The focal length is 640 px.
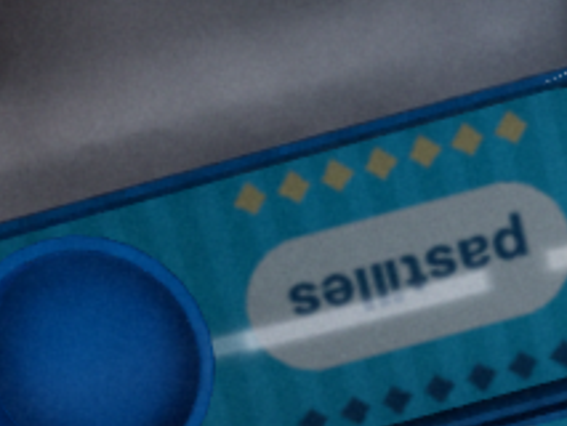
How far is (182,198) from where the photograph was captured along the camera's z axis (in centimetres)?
6.9

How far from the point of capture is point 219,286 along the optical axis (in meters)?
0.068

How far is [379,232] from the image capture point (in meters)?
0.067

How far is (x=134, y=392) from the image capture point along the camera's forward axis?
0.244ft

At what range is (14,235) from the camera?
2.72 inches

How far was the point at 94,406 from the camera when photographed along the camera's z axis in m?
0.075
